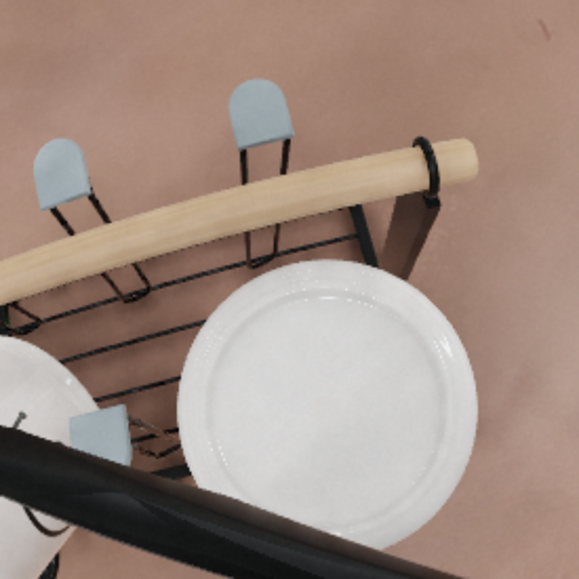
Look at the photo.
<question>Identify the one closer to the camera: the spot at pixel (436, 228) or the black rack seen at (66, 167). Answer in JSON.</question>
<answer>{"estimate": "black rack seen at (66, 167)"}</answer>
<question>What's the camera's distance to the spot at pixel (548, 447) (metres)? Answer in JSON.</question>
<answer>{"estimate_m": 0.296}</answer>
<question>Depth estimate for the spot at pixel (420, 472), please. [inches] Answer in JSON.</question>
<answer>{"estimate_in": 6.0}</answer>
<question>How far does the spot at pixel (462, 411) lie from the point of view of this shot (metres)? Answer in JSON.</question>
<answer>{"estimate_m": 0.153}</answer>
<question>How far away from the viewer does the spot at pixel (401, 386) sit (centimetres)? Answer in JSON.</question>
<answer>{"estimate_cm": 15.7}</answer>
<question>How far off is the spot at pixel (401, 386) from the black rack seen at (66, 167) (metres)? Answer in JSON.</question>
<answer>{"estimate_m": 0.134}</answer>
